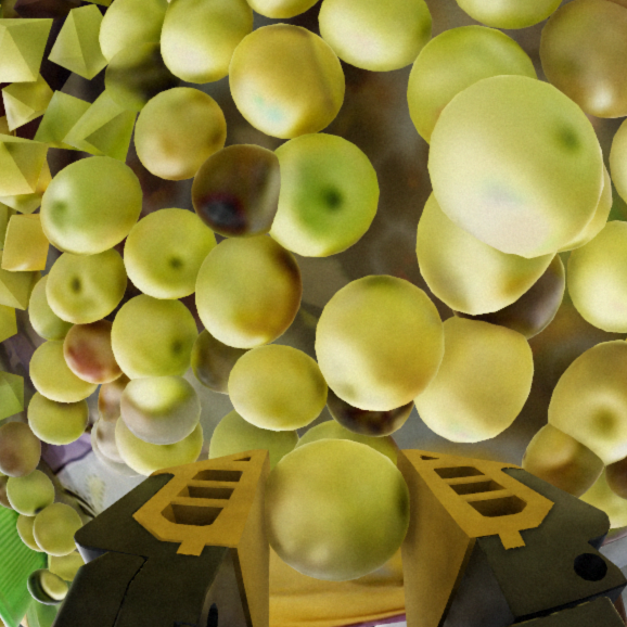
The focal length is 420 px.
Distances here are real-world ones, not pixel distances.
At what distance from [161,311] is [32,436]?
0.195m

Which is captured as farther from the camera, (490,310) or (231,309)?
(231,309)

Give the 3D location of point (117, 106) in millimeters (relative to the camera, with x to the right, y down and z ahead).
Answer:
(-79, -83, 143)

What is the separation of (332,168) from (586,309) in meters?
0.086

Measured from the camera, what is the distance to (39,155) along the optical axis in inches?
5.85

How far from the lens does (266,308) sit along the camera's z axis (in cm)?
13.1

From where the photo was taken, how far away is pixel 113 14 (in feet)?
0.392

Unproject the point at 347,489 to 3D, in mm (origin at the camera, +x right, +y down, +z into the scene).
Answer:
(8, 40, 89)

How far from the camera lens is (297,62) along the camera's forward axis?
3.96 inches

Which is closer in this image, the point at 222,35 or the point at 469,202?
the point at 469,202

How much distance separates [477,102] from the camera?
0.067 meters

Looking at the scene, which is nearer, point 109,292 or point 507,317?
point 507,317

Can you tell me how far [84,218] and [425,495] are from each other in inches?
5.24

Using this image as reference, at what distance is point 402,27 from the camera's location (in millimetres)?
100

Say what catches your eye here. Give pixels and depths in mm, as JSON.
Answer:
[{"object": "yellow plum", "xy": [453, 270], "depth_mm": 85}, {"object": "green plum", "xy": [350, 487], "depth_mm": 89}]

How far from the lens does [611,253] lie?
3.80 inches

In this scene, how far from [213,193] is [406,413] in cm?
9.7

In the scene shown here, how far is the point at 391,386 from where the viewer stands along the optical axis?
0.103 meters
